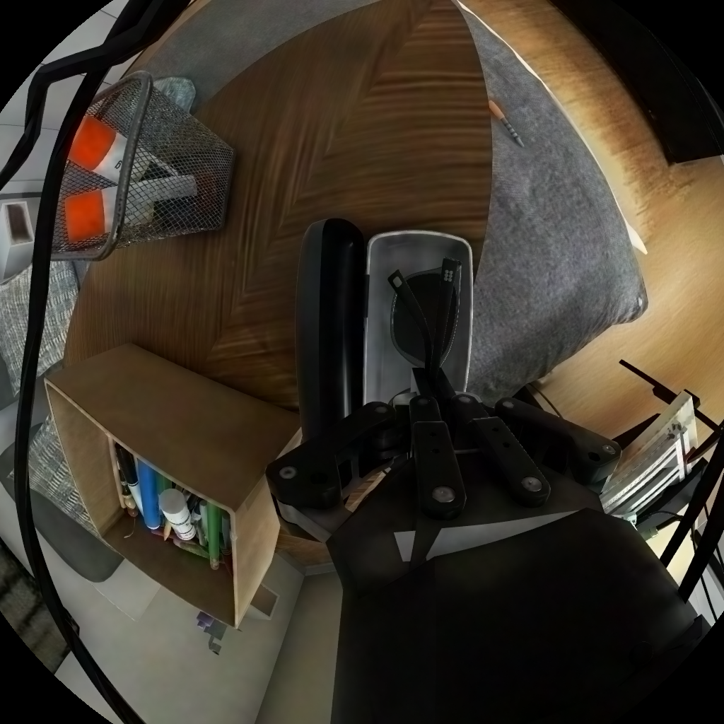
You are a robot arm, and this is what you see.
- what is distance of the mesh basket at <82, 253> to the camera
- 96 millimeters
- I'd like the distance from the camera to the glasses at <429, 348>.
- 152 millimeters
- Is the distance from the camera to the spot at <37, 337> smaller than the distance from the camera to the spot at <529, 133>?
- yes
